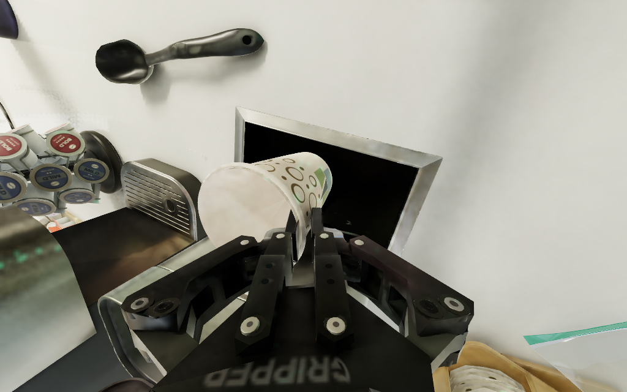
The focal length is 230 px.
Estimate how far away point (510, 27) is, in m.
0.20
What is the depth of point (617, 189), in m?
0.21
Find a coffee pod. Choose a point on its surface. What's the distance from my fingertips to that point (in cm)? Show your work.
Where the fingertips would meet: pixel (306, 219), depth ≈ 16.9 cm
Coffee pod: pixel (95, 174), depth ≈ 45.4 cm
Forward = object depth - fingertip depth = 45.4 - 16.9 = 28.5 cm
Right of the fingertips ≈ -43.3 cm
Down from the fingertips ≈ -6.1 cm
Total distance = √(forward² + right² + down²) = √(28.5² + (-43.3)² + (-6.1)²) = 52.2 cm
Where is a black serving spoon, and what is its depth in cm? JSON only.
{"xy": [120, 61], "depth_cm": 37.7}
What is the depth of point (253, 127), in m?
0.36
